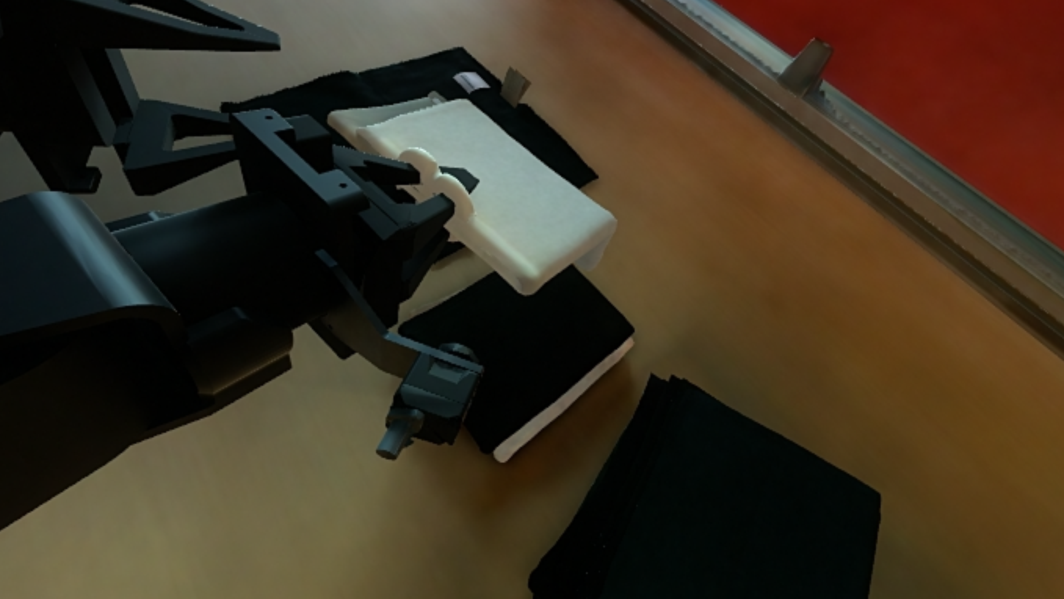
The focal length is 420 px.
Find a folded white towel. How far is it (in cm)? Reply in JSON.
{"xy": [516, 221], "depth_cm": 23.4}
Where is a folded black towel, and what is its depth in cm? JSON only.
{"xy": [709, 540], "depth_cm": 26.5}
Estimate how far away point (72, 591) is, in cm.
26.1
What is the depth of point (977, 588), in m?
0.363
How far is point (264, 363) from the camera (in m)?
0.158
